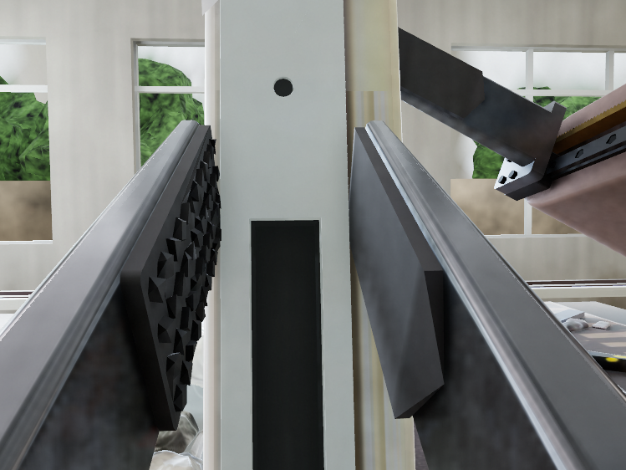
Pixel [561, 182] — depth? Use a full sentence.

By my estimate, pixel [561, 182] is 182 mm from the camera.

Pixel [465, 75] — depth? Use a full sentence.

By my estimate, pixel [465, 75] is 180 mm from the camera.

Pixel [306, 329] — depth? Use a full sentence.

By my estimate, pixel [306, 329] is 99 mm from the camera.

